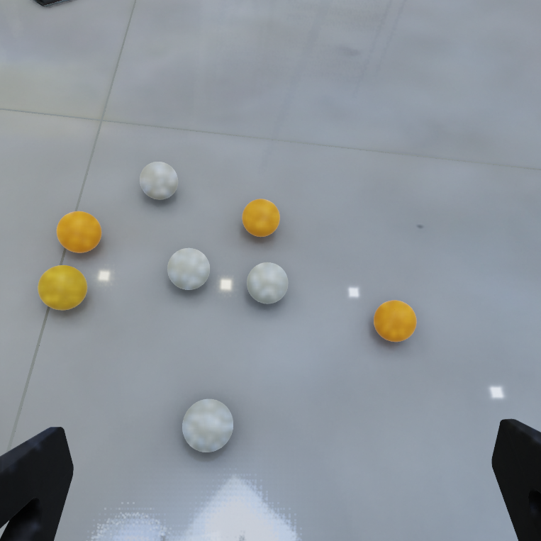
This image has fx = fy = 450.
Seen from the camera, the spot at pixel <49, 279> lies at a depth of 38.8 cm.
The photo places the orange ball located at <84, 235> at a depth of 42.4 cm.
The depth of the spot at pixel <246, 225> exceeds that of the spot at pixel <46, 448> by 38.0 cm.
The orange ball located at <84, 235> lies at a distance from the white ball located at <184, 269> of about 10.2 cm.
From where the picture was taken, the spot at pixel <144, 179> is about 47.4 cm away.
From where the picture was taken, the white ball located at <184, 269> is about 41.7 cm away.
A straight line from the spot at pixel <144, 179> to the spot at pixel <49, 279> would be 14.5 cm long.
